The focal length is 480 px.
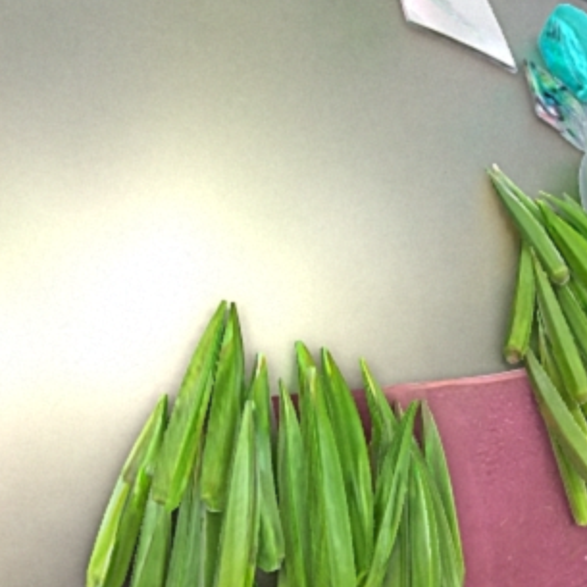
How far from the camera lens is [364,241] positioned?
0.404 metres

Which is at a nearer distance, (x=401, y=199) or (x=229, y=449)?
(x=229, y=449)

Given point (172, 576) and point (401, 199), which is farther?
point (401, 199)

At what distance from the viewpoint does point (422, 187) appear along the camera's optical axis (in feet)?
1.479

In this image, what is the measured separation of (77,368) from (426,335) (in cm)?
27.4

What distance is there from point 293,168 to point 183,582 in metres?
0.328

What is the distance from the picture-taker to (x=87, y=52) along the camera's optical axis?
38.8 centimetres

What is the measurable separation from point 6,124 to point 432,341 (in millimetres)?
402

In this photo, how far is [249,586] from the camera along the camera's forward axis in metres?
0.238

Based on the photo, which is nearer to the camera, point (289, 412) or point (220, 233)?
point (289, 412)

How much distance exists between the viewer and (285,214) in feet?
1.272

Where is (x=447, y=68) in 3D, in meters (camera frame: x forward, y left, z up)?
(0.547, -0.207, 0.278)

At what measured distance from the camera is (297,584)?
0.808 ft

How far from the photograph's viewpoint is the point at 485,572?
0.343 m

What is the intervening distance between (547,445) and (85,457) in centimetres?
40.3

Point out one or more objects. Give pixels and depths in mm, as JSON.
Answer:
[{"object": "okra pod", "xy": [439, 474], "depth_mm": 333}]

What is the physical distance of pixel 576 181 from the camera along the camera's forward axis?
0.564m

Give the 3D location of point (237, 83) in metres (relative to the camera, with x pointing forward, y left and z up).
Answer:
(0.425, 0.044, 0.198)
